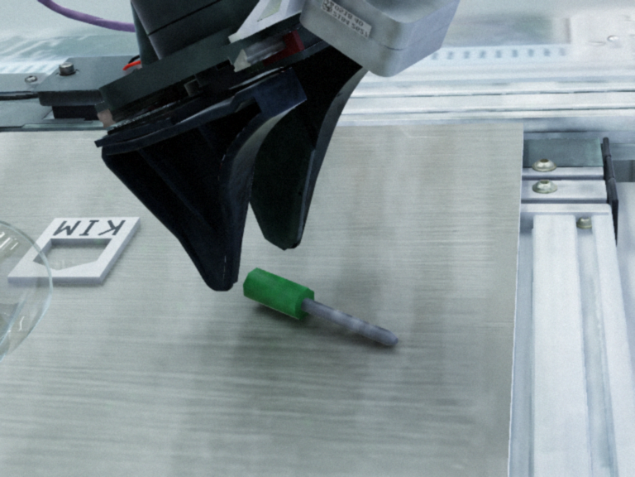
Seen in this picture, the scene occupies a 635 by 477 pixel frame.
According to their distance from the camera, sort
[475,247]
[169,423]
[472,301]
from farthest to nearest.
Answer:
[475,247] > [472,301] > [169,423]

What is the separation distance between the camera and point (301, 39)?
1.339 feet

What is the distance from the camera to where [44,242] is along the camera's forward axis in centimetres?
57.5

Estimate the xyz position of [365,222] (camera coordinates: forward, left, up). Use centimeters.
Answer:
(57.2, -2.5, 0.8)

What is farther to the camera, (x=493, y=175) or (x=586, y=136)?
(x=586, y=136)

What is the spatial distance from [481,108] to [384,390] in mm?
310

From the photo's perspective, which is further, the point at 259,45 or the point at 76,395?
the point at 76,395

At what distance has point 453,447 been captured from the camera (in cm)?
40.2

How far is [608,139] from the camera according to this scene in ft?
2.198

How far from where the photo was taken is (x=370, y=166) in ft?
2.086

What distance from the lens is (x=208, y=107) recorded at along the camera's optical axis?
43.7 cm

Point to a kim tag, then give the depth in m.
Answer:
[74, 229], 0.585 m

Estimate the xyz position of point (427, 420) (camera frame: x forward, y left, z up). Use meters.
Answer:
(0.418, -0.041, -0.068)

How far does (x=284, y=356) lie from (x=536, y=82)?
0.345m

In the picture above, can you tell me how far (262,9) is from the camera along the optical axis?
38.3 cm

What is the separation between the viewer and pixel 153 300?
1.703 ft

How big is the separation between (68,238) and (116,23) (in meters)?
0.296

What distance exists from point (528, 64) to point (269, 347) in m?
0.364
